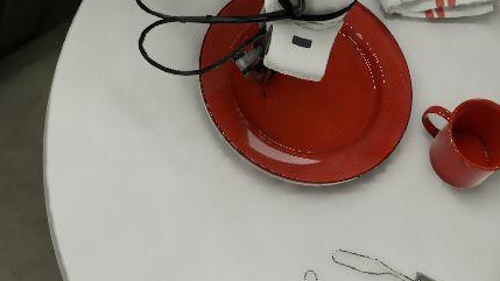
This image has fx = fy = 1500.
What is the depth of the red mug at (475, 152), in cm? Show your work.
Physical size ≈ 10.1 cm
Opposite edges: (465, 101), (481, 181)
Apparent size = √((481 − 465)² + (181 − 101)²) = 82 px
Depth = focal length × physical size ÷ apparent size = 1500 × 10.1 ÷ 82 = 184.8 cm
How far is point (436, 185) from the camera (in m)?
1.808
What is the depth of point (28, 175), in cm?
241.1
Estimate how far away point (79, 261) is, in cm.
163.1
